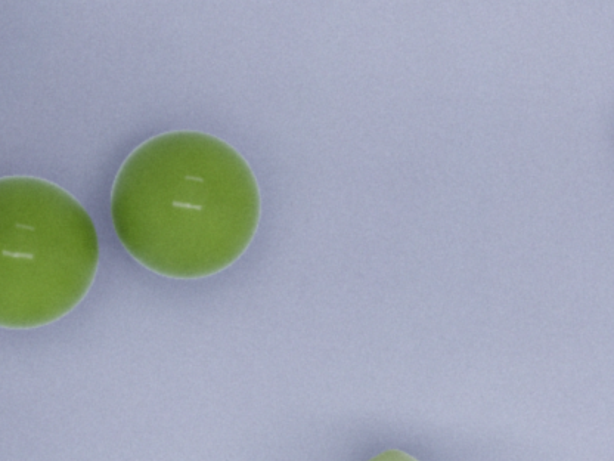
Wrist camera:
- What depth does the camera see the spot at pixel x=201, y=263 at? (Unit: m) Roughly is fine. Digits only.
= 0.25
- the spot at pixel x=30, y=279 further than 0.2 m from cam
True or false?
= true
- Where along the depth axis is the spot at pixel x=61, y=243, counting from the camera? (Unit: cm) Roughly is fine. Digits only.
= 24
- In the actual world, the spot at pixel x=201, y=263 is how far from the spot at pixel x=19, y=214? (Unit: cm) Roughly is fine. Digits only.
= 4
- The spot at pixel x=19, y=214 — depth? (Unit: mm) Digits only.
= 240
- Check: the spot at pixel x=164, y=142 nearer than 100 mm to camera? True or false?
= false
